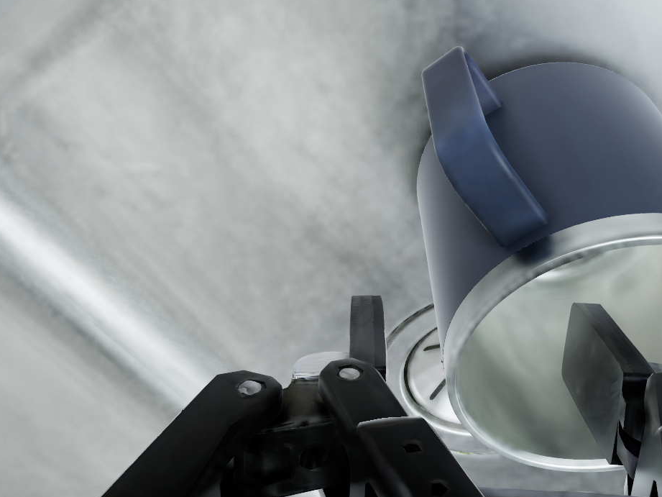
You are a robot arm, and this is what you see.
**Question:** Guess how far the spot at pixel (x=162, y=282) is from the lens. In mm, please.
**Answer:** 288

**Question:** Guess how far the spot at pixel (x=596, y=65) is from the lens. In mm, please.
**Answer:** 230

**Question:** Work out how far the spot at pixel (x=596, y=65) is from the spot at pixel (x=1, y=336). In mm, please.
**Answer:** 236

